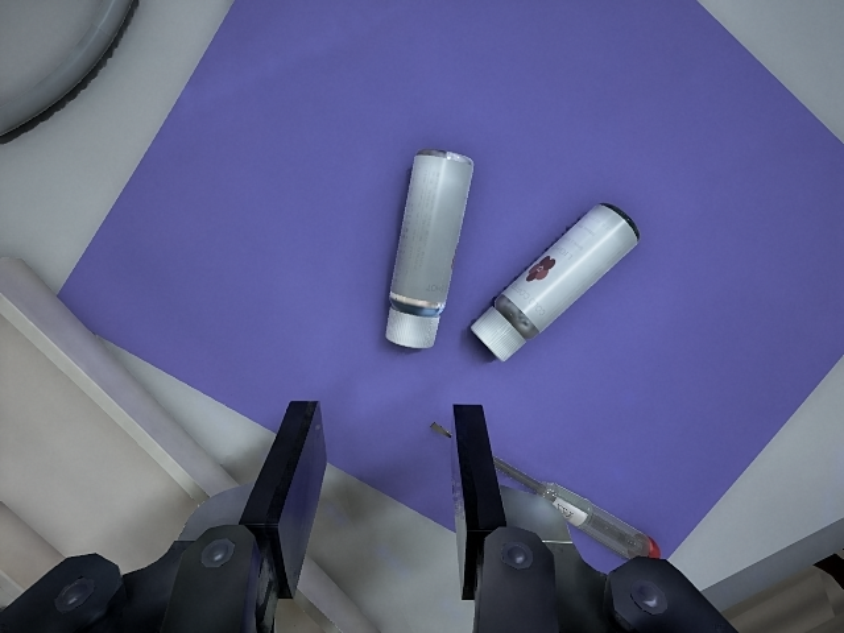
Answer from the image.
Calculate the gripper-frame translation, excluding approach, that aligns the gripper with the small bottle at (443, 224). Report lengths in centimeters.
1.7 centimetres right and 3.1 centimetres up.
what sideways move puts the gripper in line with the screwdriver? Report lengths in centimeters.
10.4 centimetres right.
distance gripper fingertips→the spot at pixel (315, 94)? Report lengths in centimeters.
13.9 centimetres.
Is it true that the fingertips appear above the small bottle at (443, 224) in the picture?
No.
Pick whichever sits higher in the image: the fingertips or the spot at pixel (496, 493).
The fingertips.
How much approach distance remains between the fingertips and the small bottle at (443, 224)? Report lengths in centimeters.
8.0 centimetres.
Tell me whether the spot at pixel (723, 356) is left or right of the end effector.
Right.
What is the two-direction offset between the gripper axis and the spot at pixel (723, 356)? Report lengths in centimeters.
15.9 centimetres right and 4.2 centimetres down.
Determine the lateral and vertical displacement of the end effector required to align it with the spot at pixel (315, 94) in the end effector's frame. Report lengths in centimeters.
3.4 centimetres left and 7.6 centimetres up.
